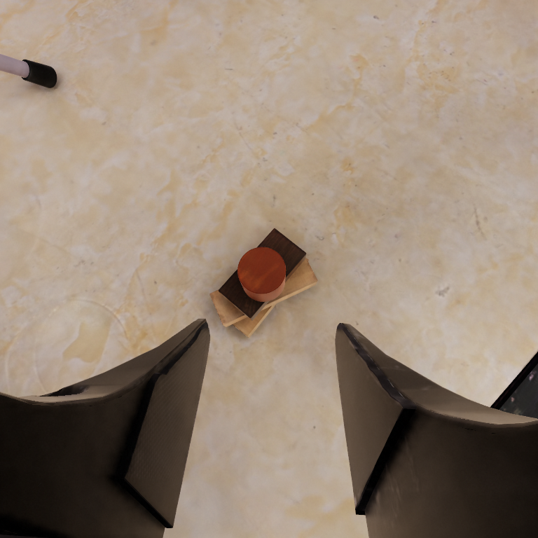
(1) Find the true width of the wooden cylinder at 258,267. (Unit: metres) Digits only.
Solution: 0.029
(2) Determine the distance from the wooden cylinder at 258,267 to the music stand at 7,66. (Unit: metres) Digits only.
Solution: 0.292
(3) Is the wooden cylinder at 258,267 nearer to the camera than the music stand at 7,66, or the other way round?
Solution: wooden cylinder
